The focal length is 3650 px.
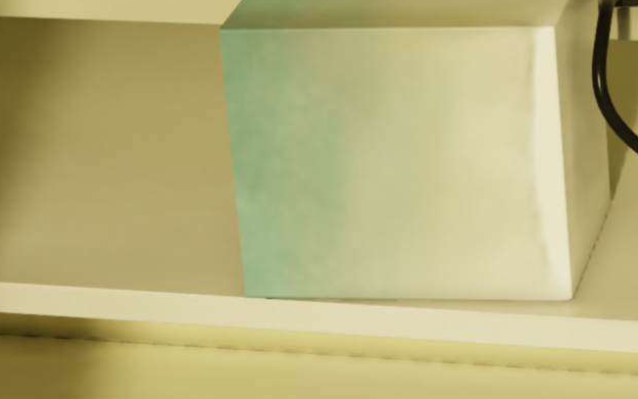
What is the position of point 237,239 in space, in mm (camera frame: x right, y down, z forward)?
(-33, 16, 1482)

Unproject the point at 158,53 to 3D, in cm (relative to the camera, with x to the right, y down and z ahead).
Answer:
(-7.6, -6.9, 173.7)

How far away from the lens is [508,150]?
1.38 m

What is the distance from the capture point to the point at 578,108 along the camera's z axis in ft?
4.63

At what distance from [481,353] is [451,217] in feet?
1.48

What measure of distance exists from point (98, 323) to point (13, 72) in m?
0.22

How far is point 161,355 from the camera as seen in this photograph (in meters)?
1.87

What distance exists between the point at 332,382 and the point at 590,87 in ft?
1.36

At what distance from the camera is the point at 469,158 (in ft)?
4.53

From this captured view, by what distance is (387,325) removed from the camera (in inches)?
55.20

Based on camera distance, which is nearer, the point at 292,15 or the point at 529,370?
the point at 292,15

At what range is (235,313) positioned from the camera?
1.42 meters

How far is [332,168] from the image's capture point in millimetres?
1391

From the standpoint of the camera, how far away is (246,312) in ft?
4.66

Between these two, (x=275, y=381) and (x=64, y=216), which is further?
(x=275, y=381)

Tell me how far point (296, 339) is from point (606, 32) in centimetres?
49.9

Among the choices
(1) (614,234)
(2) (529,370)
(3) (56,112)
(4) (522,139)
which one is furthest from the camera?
(2) (529,370)
